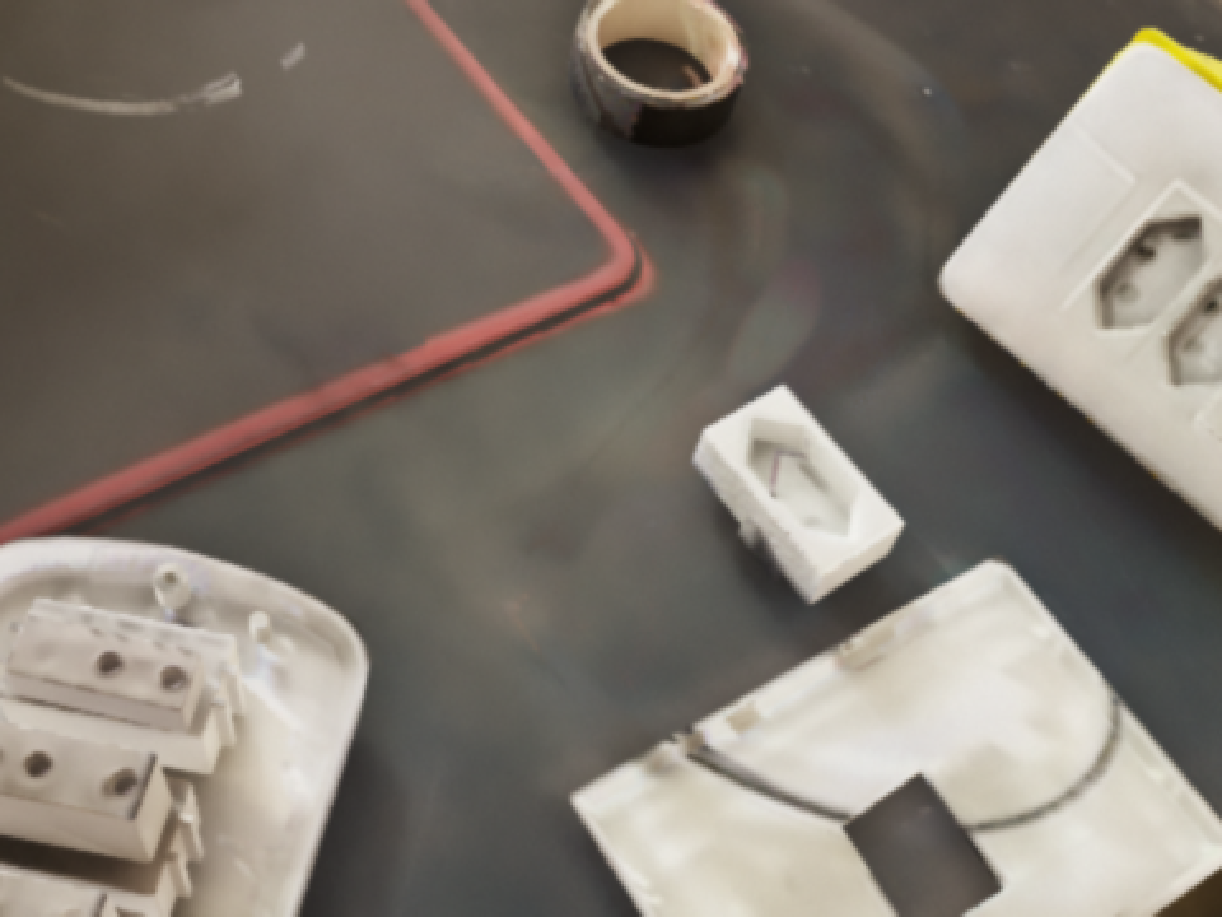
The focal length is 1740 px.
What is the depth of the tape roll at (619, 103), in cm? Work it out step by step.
Physical size ≈ 4.6 cm
Edge pixels: (568, 73), (745, 73)
Size in the image = 745 − 568 = 177 px
Distance from the camera = focal length × physical size / size in the image = 1740 × 4.6 / 177 = 45.2 cm
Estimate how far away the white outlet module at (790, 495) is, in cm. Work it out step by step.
Physical size ≈ 4.5 cm
Edge pixels: (724, 418), (856, 572)
Size in the image = √((856 − 724)² + (572 − 418)²) = 203 px
Distance from the camera = focal length × physical size / size in the image = 1740 × 4.5 / 203 = 38.6 cm
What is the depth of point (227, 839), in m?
0.33
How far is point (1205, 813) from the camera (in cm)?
37.0
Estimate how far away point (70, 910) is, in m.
0.28
